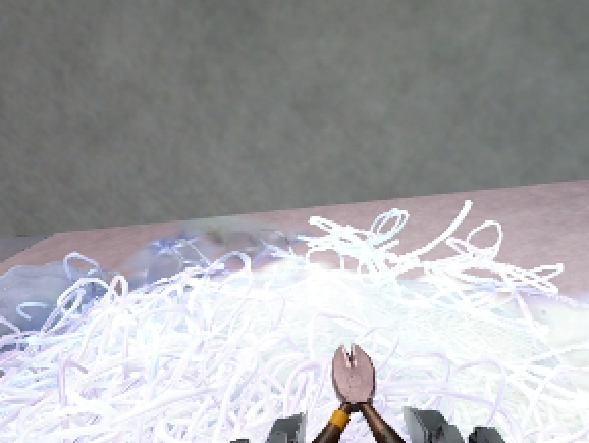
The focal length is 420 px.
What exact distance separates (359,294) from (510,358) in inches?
6.51

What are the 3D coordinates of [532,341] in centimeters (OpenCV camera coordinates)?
(23.6, 12.2, 37.1)

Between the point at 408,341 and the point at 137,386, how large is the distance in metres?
0.22

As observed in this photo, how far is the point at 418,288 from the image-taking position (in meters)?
0.49

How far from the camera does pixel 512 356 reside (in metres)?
0.35

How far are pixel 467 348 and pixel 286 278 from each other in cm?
31.4

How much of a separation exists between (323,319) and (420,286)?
18.6 centimetres

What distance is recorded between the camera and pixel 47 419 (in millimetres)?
255

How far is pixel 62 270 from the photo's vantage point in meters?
0.65

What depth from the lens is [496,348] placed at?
360 millimetres

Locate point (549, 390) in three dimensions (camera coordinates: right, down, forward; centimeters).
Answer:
(21.5, 14.5, 31.1)

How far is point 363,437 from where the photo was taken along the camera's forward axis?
0.21 metres

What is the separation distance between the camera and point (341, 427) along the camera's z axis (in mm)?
191

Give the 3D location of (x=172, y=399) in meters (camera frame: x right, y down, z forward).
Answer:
(-0.058, 0.089, 0.209)

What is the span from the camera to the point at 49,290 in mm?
606

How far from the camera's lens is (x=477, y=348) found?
0.36 m
